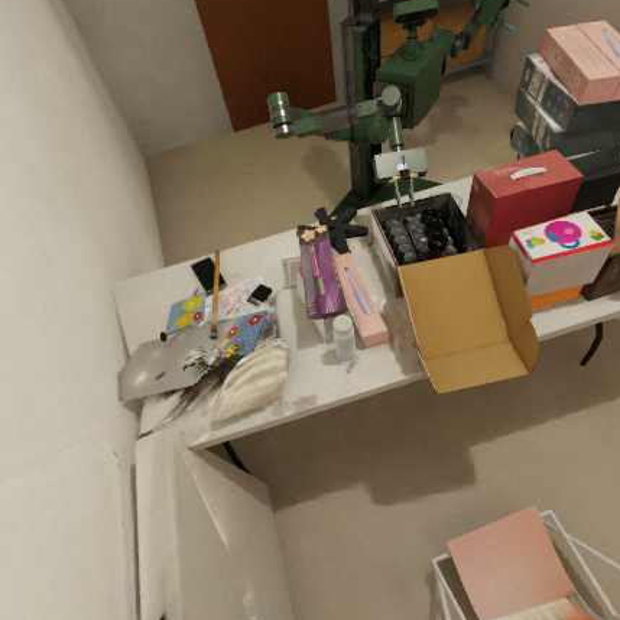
which is deeper the open cardboard box near x=463, y=341 or the spot at x=213, y=590
Tell me briefly.
The more distant is the open cardboard box near x=463, y=341.
the cream cloth near x=239, y=392 further than 5 feet from cam
True or false?
false
Estimate depth: the silver grey sheet near x=132, y=382. Give it in feet. Tell me briefly.
Estimated at 4.1 feet.
Can you tell how far the spot at x=380, y=493 is from the camera? Give it in feet. Tell me briefly.
About 5.3 feet.
